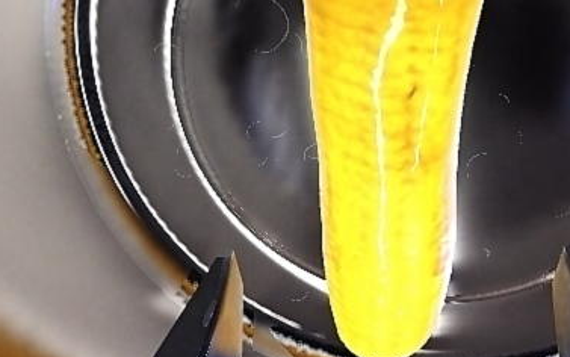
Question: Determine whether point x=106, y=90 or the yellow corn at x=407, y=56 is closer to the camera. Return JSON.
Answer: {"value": "yellow corn at x=407, y=56"}

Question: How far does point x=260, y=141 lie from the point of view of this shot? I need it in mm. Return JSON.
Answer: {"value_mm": 192}

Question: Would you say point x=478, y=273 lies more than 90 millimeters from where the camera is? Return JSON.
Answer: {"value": true}

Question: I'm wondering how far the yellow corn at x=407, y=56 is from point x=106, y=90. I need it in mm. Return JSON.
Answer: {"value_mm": 94}

